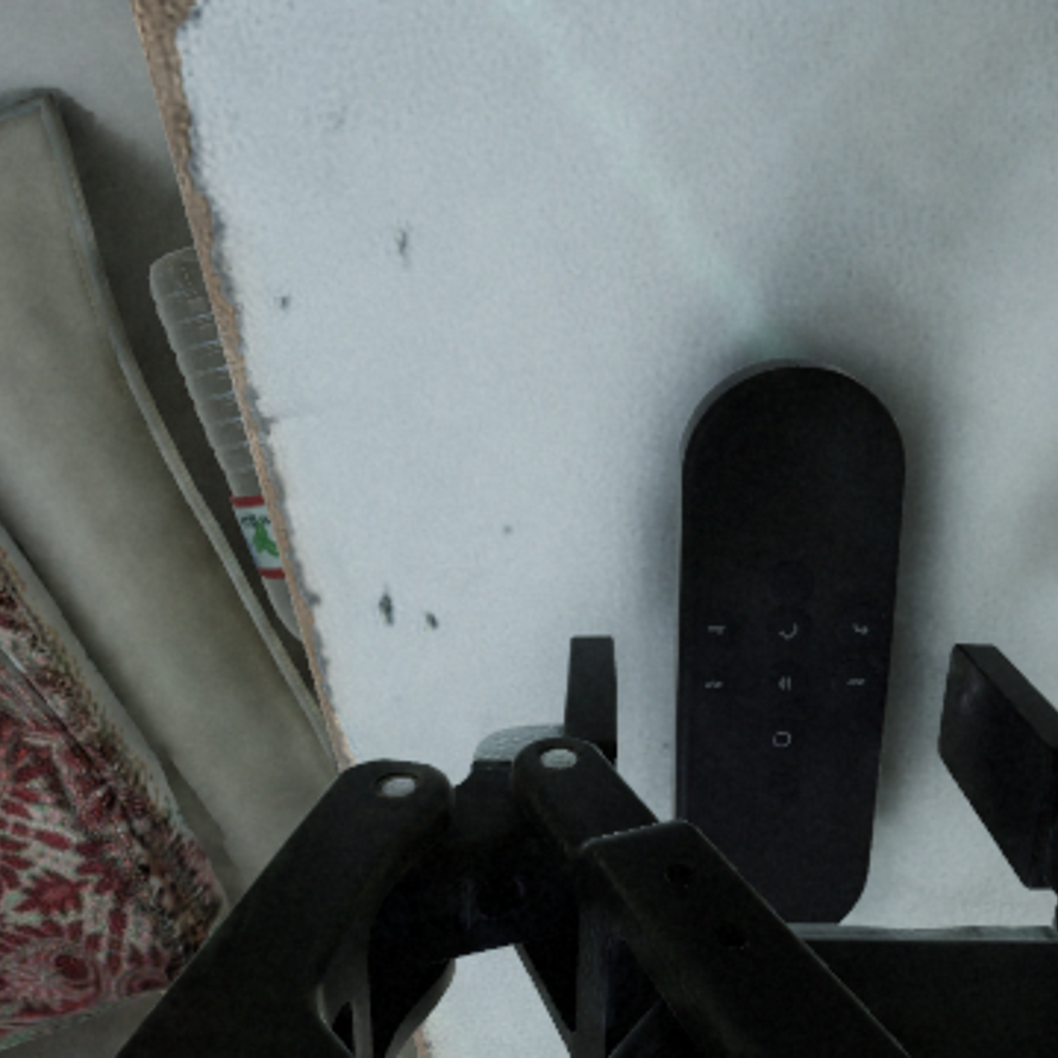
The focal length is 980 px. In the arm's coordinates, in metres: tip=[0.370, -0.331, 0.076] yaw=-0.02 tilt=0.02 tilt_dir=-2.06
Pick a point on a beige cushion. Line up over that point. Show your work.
Beige cushion: pixel (22, 265)
Where the gripper would land: (763, 656)
Offset right in the picture ~ -0.246 m
Offset up in the picture ~ 0.049 m
Picture right, in the arm's axes = (cos(yaw), sin(yaw)) = (cos(-0.02), sin(-0.02)) = (1.000, -0.020)
Picture up, in the arm's axes = (-sin(yaw), cos(yaw)) = (0.020, 1.000)
Move = offset right * picture right + offset up * picture up = -0.246 * (1.000, -0.020) + 0.049 * (0.020, 1.000) = (-0.245, 0.054) m
New position = tip + move = (0.370, -0.331) + (-0.245, 0.054) = (0.125, -0.277) m
Length of the move = sqrt((-0.245)**2 + 0.054**2) = 0.251 m
Lined up already (within 0.02 m)? 0.251 >= 0.02, so no
